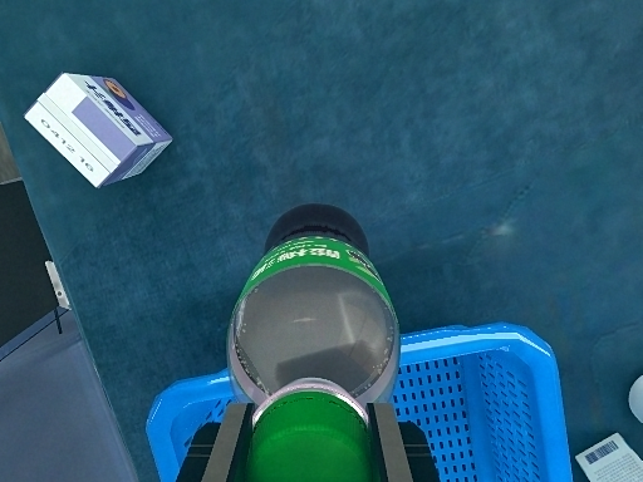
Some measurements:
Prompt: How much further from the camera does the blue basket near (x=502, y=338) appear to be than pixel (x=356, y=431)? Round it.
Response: roughly 23 centimetres

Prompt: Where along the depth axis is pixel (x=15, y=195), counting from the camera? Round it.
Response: roughly 63 centimetres

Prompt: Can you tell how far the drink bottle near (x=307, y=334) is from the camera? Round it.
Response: roughly 18 centimetres

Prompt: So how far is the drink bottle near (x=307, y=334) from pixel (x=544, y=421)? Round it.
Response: roughly 27 centimetres

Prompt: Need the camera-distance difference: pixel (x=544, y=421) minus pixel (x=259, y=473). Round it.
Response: roughly 25 centimetres

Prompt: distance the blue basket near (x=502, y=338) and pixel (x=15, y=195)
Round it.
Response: roughly 51 centimetres

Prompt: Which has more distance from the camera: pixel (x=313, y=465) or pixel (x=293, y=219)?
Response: pixel (x=293, y=219)

